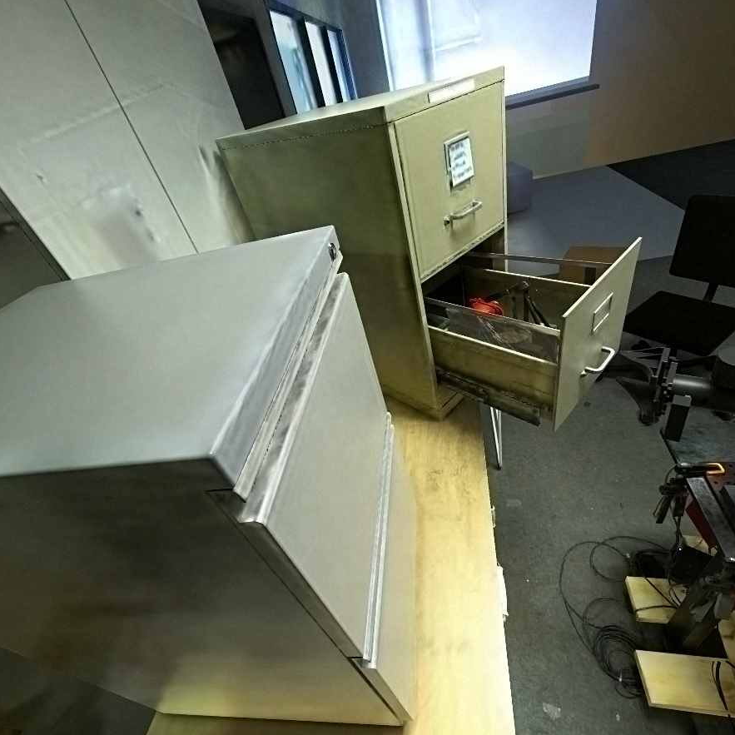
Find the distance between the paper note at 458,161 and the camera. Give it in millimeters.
829mm.

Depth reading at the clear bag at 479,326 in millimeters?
851mm.

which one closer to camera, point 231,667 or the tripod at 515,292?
Point 231,667.

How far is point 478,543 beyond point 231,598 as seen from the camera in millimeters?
480mm.

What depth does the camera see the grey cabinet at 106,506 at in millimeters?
247mm.

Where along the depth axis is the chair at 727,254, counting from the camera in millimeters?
1799mm.

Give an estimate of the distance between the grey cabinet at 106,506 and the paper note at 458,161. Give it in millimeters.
866mm.

